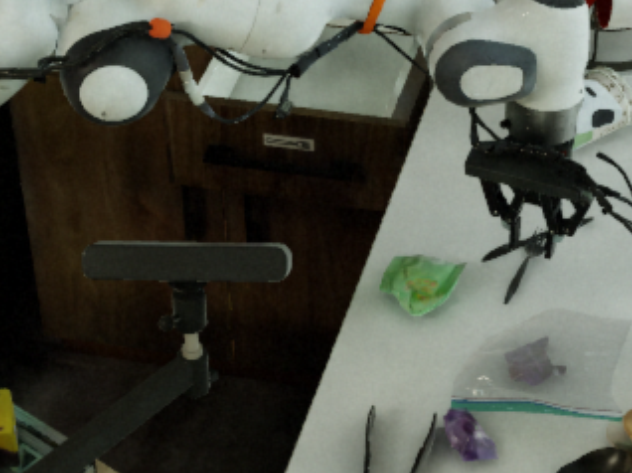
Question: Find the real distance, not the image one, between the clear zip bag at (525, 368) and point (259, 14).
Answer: 0.49 meters

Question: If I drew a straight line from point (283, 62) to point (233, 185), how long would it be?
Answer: 0.29 meters

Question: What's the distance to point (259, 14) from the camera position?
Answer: 1.88 meters

